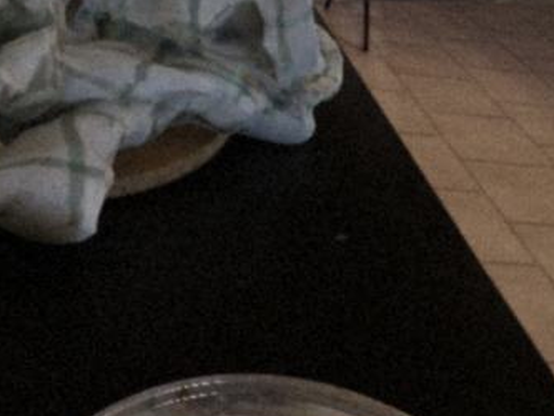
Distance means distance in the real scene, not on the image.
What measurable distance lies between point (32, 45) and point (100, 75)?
0.03 meters

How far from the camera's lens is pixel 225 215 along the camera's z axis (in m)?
0.27

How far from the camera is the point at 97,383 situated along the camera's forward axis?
0.617ft

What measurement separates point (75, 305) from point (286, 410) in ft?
0.37

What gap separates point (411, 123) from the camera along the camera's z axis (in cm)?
218.7

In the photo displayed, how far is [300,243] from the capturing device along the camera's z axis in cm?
26.2

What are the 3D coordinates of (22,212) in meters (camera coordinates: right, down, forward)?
(-0.075, 0.001, 0.198)

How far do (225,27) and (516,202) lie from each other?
67.23 inches

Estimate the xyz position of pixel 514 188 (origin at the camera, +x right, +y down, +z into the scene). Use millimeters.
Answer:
(637, -53, 1951)

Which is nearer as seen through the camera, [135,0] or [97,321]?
[97,321]

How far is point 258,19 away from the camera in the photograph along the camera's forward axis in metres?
0.31

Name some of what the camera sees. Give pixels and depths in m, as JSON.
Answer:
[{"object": "round brown tableware", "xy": [153, 163], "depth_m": 0.271}]

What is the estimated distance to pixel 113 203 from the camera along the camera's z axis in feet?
0.85

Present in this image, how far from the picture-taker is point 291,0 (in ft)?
0.91

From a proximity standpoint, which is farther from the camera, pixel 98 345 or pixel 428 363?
pixel 428 363

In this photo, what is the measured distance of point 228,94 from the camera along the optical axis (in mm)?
282

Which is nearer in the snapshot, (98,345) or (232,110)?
(98,345)

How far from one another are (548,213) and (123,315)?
1.81m
